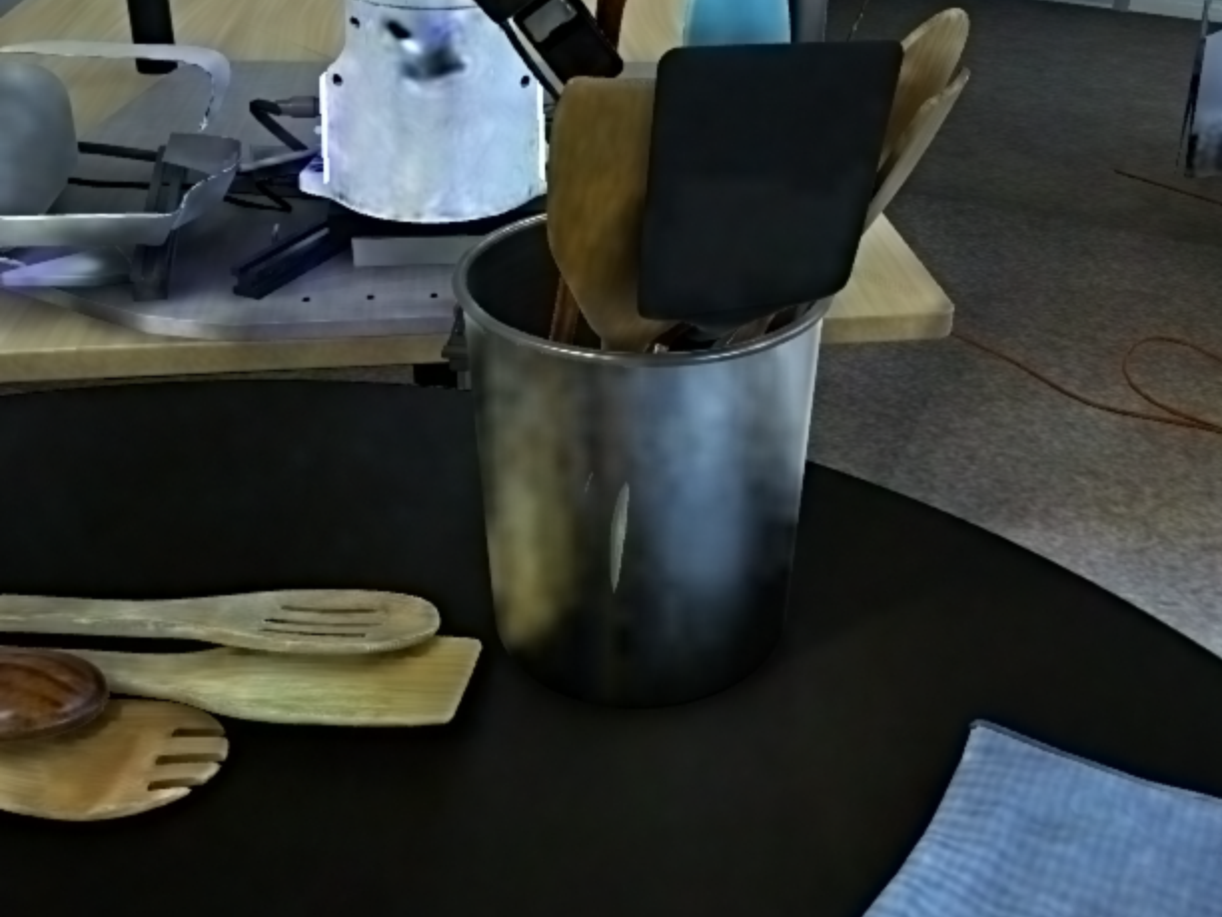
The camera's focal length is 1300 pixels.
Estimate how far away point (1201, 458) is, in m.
2.156
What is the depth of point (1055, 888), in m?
0.423
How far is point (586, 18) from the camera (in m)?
0.442
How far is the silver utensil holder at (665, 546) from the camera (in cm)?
49.7
